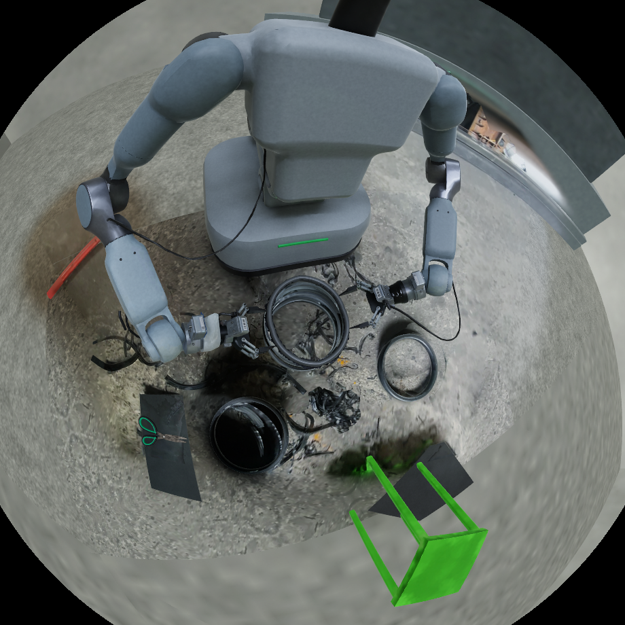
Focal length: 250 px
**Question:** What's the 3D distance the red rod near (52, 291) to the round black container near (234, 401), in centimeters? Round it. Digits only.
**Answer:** 104

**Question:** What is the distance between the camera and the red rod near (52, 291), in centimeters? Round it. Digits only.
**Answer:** 71

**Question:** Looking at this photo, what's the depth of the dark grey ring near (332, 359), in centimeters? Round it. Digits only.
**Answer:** 67

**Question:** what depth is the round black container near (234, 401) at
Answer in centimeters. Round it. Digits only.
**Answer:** 74

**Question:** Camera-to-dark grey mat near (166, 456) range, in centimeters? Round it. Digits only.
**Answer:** 65

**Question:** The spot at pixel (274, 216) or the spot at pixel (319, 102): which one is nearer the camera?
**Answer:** spot at pixel (319, 102)

